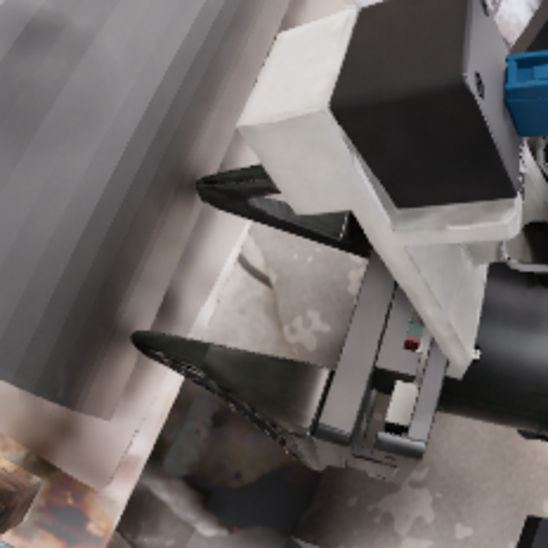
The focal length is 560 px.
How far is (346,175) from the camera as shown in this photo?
98 millimetres

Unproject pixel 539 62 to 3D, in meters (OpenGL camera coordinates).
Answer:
(0.047, 0.034, -0.084)

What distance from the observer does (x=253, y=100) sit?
0.100 meters

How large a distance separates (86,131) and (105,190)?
0.016 metres

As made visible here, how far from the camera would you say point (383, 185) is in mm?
99

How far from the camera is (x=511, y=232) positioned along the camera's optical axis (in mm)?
93

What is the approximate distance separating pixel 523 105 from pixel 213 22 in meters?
0.116

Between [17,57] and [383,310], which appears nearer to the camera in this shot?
[17,57]

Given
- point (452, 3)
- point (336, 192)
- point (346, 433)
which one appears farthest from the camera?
point (346, 433)

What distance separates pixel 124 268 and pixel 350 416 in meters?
0.074

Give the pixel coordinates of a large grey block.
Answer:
[20, 187]

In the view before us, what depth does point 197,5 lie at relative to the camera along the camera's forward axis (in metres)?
0.156

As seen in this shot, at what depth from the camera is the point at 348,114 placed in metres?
0.086

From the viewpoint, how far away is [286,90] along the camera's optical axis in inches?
3.75

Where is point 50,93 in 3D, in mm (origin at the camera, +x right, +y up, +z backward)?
(-52, 42, -119)

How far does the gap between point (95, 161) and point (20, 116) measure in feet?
0.078

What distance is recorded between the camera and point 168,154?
16.1cm

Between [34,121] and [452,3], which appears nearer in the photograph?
[452,3]
